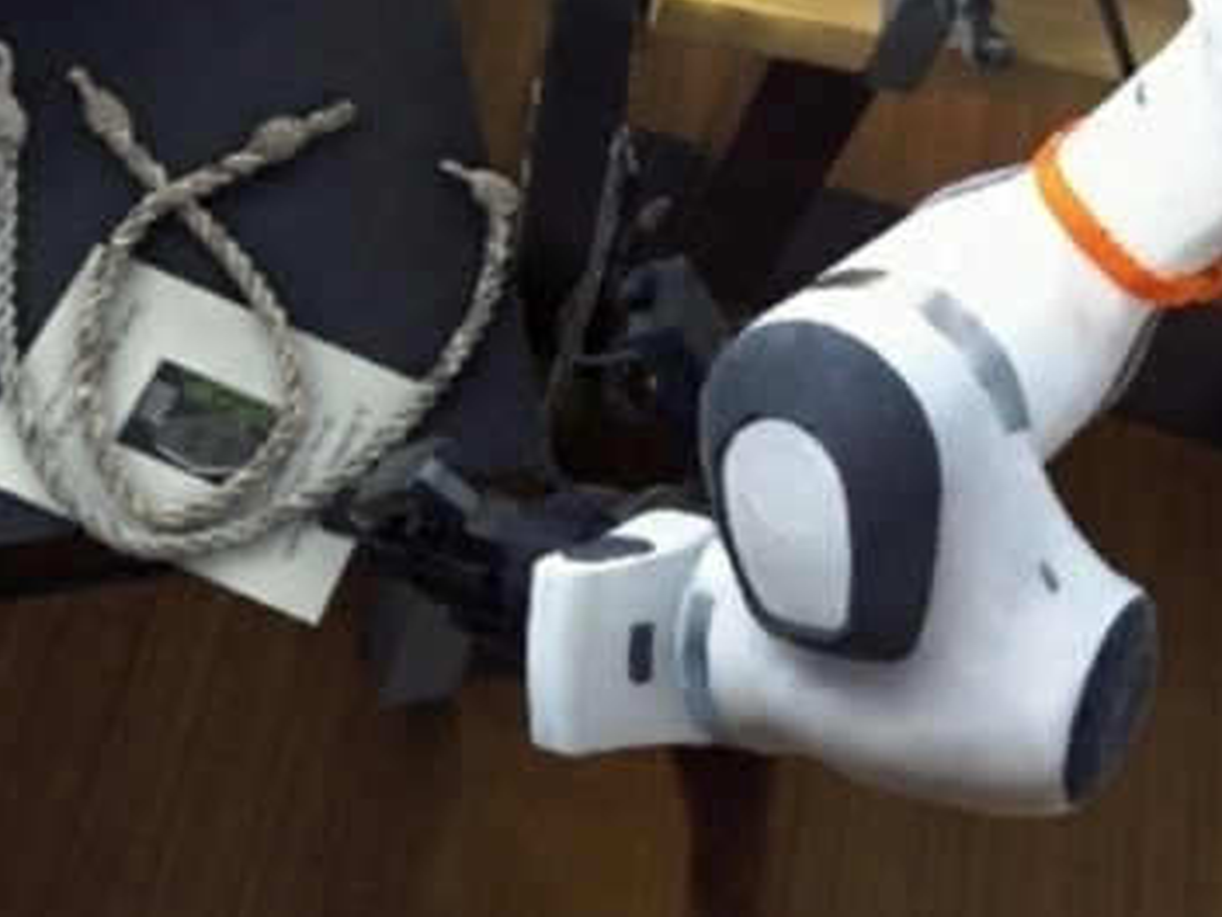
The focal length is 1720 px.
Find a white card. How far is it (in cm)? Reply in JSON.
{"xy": [182, 352], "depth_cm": 82.4}
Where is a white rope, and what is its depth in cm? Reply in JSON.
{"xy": [60, 491], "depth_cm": 77.0}
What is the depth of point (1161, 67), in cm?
53.7
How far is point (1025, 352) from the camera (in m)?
0.55
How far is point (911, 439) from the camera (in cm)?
50.5
